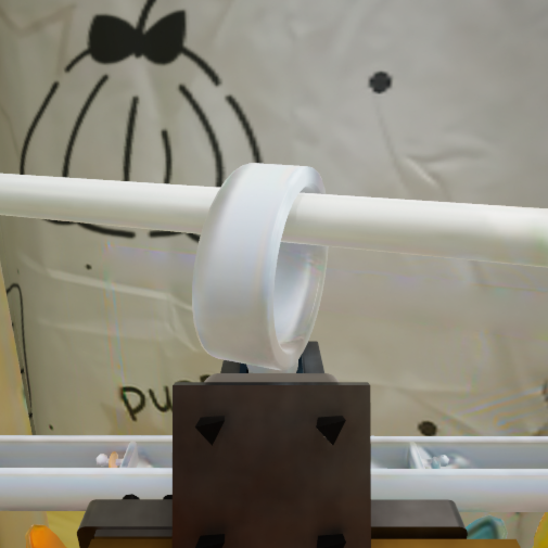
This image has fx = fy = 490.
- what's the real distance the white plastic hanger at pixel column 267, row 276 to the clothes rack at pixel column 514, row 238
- ~5.6 centimetres
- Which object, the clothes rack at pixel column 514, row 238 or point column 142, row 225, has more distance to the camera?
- Point column 142, row 225 is the farther one.
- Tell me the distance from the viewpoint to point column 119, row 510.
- I'd estimate 9.2 centimetres.
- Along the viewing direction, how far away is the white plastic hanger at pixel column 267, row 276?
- Roughly 10.5 centimetres.
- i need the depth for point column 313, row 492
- About 6.7 centimetres.
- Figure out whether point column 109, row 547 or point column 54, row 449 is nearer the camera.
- I'd say point column 109, row 547.
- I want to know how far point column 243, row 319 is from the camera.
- 10.9 centimetres or so.
